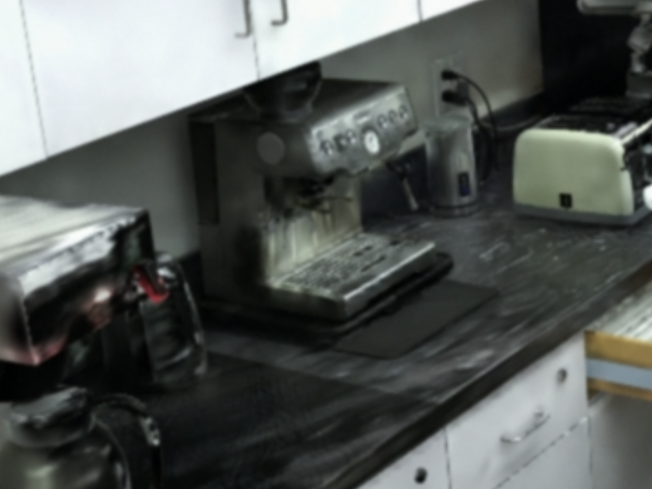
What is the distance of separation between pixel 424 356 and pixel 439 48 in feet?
3.18

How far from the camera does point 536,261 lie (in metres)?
2.75

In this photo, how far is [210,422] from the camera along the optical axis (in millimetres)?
2248

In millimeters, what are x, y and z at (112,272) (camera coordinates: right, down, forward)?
(-236, 31, 1709)

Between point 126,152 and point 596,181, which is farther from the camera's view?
point 596,181

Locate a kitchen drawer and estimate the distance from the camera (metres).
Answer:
(497, 442), 2.386 metres

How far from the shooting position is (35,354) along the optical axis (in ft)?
5.31

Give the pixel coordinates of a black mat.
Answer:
[400,325]

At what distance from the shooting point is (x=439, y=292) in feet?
8.65

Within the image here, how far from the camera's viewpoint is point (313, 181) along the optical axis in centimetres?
244.0

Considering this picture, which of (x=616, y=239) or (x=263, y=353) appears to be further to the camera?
(x=616, y=239)

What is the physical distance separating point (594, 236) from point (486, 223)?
22.8cm

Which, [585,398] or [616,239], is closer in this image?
[585,398]

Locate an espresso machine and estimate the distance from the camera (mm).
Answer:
(283, 135), 2431 mm

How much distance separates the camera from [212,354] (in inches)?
98.03

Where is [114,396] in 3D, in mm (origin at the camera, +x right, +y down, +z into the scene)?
(-248, 179, 1812)

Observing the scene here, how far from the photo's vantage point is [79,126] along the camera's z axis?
200.6 cm

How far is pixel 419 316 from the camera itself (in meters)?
2.54

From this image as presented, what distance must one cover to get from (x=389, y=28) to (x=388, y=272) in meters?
0.40

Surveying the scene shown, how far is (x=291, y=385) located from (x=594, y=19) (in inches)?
50.02
